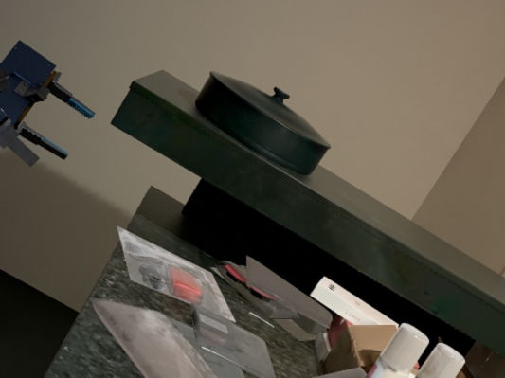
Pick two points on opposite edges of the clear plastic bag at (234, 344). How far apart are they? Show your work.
True size ~ 14.9 cm
Edge pixels: (191, 320), (272, 365)
Size in the image = sqrt((272 - 191)**2 + (365 - 320)**2) = 93 px
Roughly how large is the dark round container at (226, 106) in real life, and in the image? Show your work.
True size ~ 27.0 cm
Edge pixels: (205, 81), (323, 155)
Size in the image = sqrt((323 - 205)**2 + (155 - 81)**2) = 139 px
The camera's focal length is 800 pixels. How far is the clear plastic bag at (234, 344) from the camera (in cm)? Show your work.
Distance from the camera = focal length * true size / size in the image = 800 * 14.9 / 93 = 128.2 cm
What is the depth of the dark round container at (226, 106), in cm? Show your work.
Distance from the camera = focal length * true size / size in the image = 800 * 27.0 / 139 = 155.4 cm
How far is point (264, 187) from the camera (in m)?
1.481
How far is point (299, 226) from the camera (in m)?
1.499
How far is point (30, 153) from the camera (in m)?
1.053
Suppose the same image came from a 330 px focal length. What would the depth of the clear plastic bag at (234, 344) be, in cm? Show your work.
Distance from the camera = focal length * true size / size in the image = 330 * 14.9 / 93 = 52.9 cm
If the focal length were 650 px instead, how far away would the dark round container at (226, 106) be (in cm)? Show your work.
Distance from the camera = focal length * true size / size in the image = 650 * 27.0 / 139 = 126.3 cm
